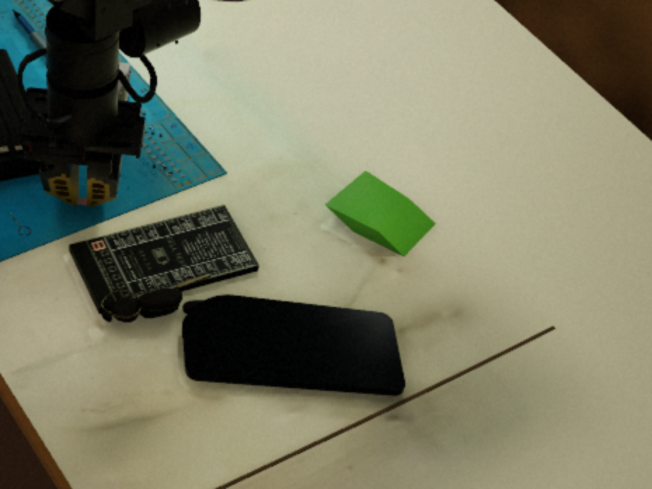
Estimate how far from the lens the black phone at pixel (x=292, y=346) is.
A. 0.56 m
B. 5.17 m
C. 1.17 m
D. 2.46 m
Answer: C
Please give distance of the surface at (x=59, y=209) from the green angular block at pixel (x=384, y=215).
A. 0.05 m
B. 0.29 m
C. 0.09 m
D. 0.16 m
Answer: B
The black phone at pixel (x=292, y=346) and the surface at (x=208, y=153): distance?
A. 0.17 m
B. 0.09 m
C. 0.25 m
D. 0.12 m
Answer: C
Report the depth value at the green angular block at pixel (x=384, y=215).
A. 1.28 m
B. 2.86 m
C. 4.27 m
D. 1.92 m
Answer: A
